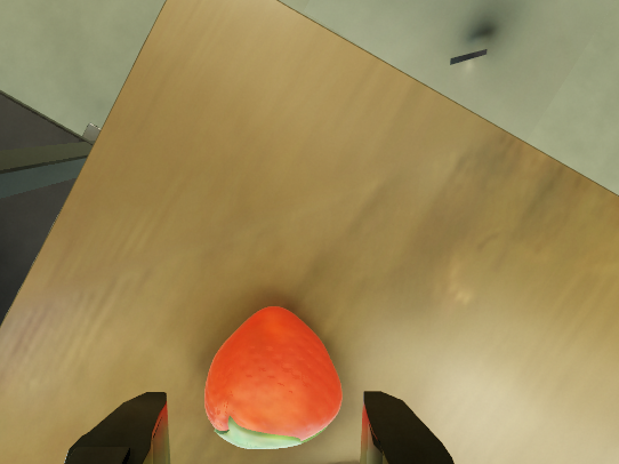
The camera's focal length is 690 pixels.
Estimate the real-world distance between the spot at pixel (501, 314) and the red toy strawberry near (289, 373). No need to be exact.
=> 8 cm.
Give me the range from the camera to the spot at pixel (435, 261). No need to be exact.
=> 24 cm.
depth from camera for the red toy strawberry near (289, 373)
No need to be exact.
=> 21 cm.
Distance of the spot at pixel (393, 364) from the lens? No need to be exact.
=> 25 cm.
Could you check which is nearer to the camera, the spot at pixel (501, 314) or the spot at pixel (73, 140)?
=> The spot at pixel (501, 314).
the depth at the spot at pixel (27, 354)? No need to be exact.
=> 24 cm.
